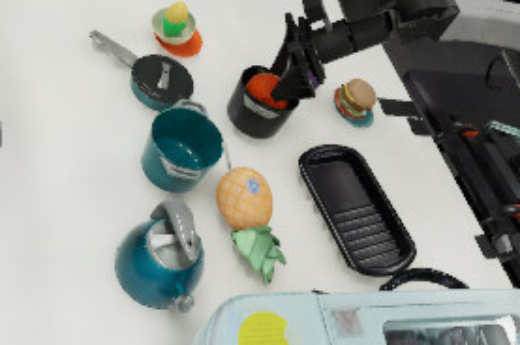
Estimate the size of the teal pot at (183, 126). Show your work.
Actual size ≈ 14.0 cm
Edges: (152, 183), (207, 112)
Size in pixels = √((207 - 152)² + (183 - 112)²) = 90 px
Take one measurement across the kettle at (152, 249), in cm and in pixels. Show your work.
Actual size ≈ 11.8 cm
Edges: (122, 240), (206, 266)
Size in pixels = √((206 - 122)² + (266 - 240)²) = 88 px
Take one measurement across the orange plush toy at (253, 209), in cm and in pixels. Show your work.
Actual size ≈ 7.2 cm
Edges: (227, 221), (271, 201)
Size in pixels = √((271 - 227)² + (221 - 201)²) = 48 px
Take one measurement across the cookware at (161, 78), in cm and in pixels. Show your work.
Actual size ≈ 11.0 cm
Edges: (133, 64), (191, 93)
Size in pixels = √((191 - 133)² + (93 - 64)²) = 65 px
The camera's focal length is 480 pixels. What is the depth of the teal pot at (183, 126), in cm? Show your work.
Distance from the camera = focal length · actual size / size in pixels = 480 · 14.0 / 90 = 74.7 cm
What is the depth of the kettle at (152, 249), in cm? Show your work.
Distance from the camera = focal length · actual size / size in pixels = 480 · 11.8 / 88 = 64.4 cm
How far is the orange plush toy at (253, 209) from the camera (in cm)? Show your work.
Distance from the camera = focal length · actual size / size in pixels = 480 · 7.2 / 48 = 72.0 cm
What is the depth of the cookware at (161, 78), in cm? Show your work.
Distance from the camera = focal length · actual size / size in pixels = 480 · 11.0 / 65 = 81.2 cm
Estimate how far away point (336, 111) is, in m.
1.00
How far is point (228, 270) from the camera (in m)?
0.72
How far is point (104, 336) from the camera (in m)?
0.61
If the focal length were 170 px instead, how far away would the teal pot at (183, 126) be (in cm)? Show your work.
Distance from the camera = focal length · actual size / size in pixels = 170 · 14.0 / 90 = 26.4 cm
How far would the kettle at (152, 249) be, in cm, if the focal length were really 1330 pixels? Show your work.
Distance from the camera = focal length · actual size / size in pixels = 1330 · 11.8 / 88 = 178.3 cm
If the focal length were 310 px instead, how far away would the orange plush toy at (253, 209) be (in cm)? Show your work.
Distance from the camera = focal length · actual size / size in pixels = 310 · 7.2 / 48 = 46.5 cm
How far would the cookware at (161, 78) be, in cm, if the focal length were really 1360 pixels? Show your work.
Distance from the camera = focal length · actual size / size in pixels = 1360 · 11.0 / 65 = 230.2 cm
